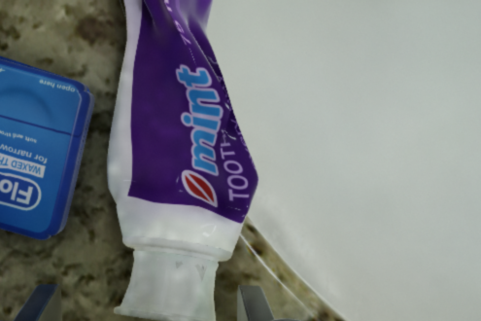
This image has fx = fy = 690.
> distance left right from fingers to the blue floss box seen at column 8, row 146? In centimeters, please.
left 4.3 cm
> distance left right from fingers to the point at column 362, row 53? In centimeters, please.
right 9.9 cm
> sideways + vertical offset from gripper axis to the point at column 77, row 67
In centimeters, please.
left 2.4 cm / up 7.1 cm
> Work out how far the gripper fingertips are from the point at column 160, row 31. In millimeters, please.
80 mm
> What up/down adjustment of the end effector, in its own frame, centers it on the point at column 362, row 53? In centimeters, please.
up 8.3 cm
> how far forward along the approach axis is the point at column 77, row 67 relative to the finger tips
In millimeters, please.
36 mm
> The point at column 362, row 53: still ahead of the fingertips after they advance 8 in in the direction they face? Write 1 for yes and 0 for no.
0
